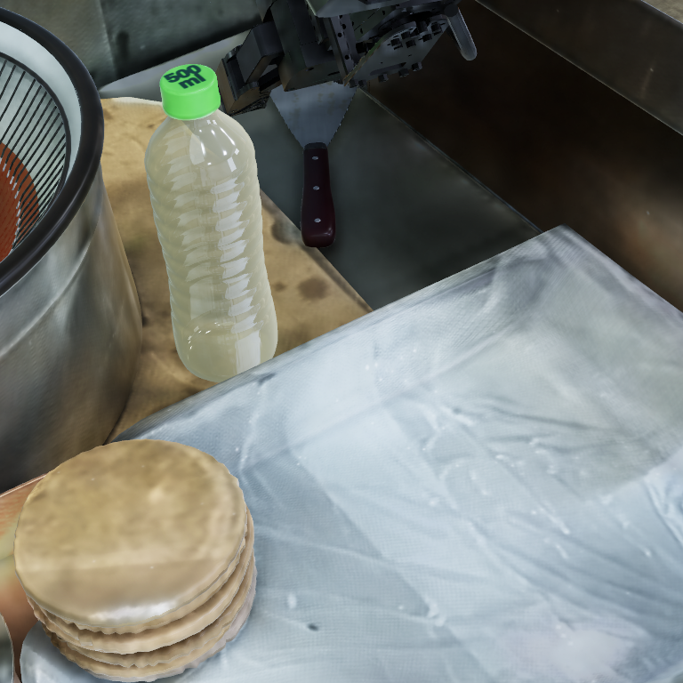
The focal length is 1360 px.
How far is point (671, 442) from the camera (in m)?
0.742
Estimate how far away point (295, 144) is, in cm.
101.0
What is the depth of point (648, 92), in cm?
70.5
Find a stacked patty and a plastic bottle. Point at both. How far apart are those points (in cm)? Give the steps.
Stacked patty: at (94, 664), depth ≈ 66.0 cm
Plastic bottle: at (234, 300), depth ≈ 77.6 cm
Gap in the image plane ≈ 19.1 cm
Depth gap = 77.6 − 66.0 = 11.6 cm
Distance = √(gap in the image plane² + depth gap²) = √(19.1² + 11.6²) = 22.3 cm
